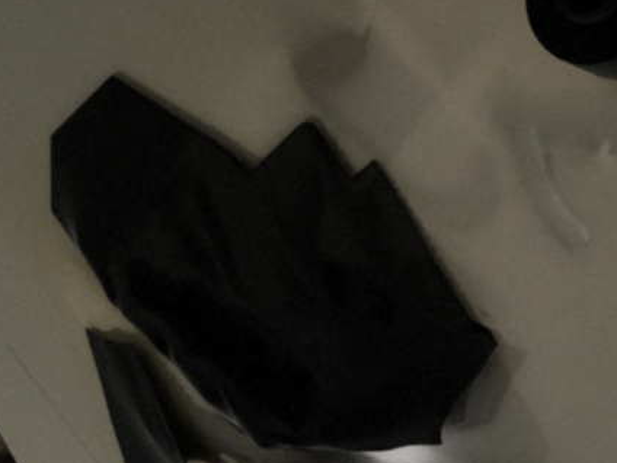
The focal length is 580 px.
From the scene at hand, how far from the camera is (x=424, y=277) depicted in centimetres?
38.8

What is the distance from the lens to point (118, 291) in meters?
0.53

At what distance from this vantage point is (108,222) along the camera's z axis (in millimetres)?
527

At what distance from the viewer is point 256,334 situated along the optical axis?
0.47m

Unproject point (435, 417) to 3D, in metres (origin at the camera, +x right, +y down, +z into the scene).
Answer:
(0.094, 0.135, 0.391)

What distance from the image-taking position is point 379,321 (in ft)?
1.33

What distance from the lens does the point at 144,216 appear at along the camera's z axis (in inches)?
19.88

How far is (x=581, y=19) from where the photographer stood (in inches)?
8.07

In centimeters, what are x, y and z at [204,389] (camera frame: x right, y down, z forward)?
(-8.6, 14.2, 50.6)

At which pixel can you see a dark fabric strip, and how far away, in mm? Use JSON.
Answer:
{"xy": [159, 454], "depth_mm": 631}

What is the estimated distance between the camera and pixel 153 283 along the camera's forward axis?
50.6cm
